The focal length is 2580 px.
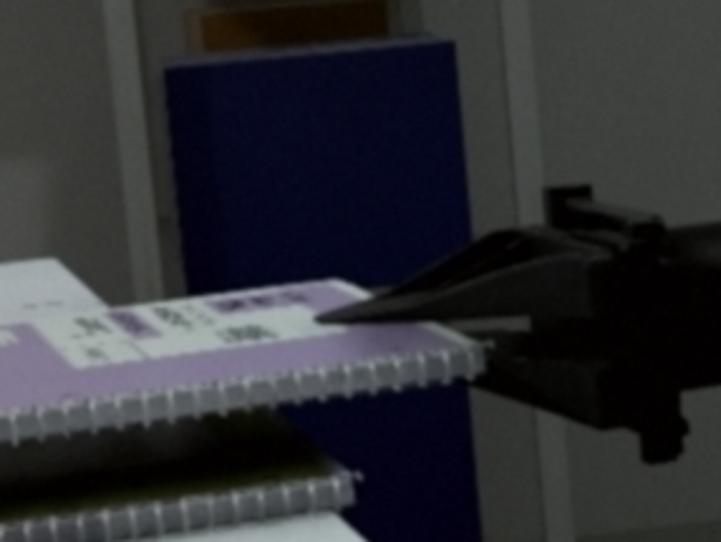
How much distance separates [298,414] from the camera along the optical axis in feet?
8.907

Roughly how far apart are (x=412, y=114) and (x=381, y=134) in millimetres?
38

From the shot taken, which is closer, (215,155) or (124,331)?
(124,331)

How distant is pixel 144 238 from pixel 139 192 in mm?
46

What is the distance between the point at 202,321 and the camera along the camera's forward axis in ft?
3.049

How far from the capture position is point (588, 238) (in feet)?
2.789

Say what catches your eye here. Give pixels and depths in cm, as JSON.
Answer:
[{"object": "purple notebook", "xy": [180, 371], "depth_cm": 82.3}]

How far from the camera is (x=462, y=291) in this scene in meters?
0.864

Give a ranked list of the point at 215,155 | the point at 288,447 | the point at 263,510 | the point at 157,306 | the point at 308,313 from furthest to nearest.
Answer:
the point at 215,155, the point at 157,306, the point at 308,313, the point at 288,447, the point at 263,510

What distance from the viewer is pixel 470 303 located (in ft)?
2.832

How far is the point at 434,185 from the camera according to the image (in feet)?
8.900

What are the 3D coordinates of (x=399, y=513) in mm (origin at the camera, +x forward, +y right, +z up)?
(2745, 42, -258)

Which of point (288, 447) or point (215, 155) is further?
point (215, 155)

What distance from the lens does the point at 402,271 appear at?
2.721m

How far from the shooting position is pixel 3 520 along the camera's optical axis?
0.790 m

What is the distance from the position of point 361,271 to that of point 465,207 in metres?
0.128

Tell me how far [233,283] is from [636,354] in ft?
6.216

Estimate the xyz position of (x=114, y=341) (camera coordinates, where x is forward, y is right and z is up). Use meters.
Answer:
(0.902, -0.086, -0.025)
